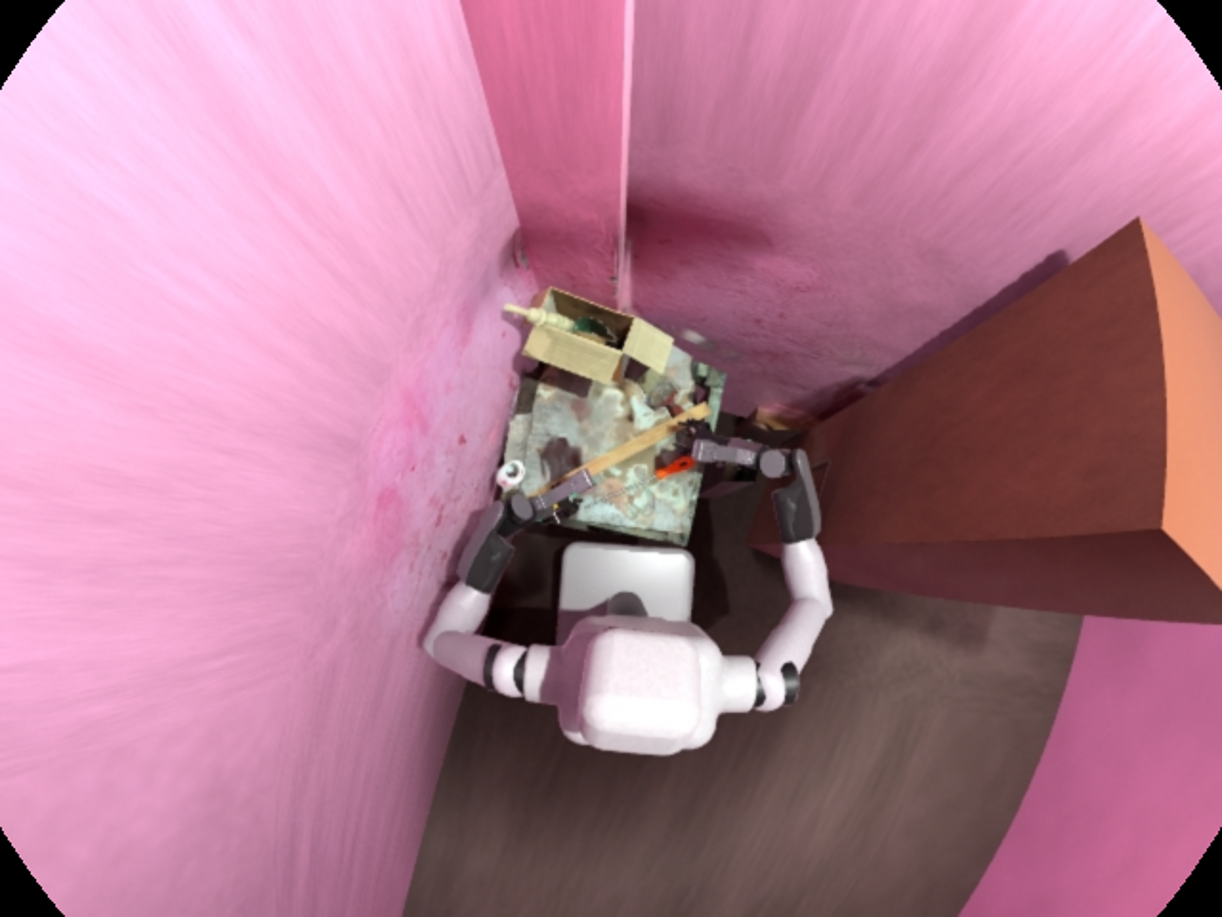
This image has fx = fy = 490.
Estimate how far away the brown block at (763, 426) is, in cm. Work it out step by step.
Real size ≈ 21.1 cm
Endpoints: (742, 420), (795, 435)
Apparent size = √((795 - 742)² + (435 - 420)²) = 55 px
Depth = focal length × real size / apparent size = 490 × 21.1 / 55 = 188.0 cm
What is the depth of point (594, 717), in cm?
50.7
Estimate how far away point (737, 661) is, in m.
0.75
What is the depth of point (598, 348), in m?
1.10
